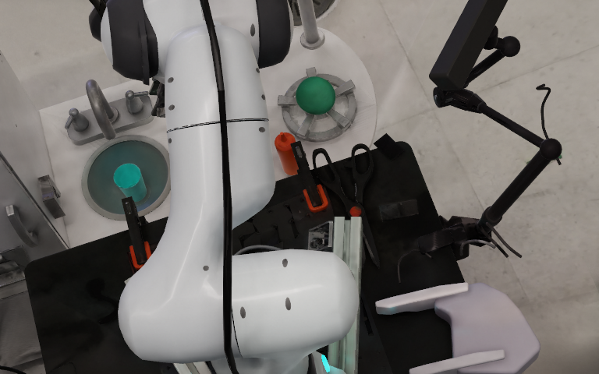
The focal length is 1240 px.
deeper object, point [441, 244] vs the teal cup near [130, 177]: the teal cup near [130, 177]
the tap spout near [95, 101] depth from viewpoint: 2.04 m
distance camera to the green ball near [315, 97]: 2.10 m
viewer distance to the black scissors near [351, 209]: 1.78 m
measured depth of the faucet handle near [132, 100]: 2.16 m
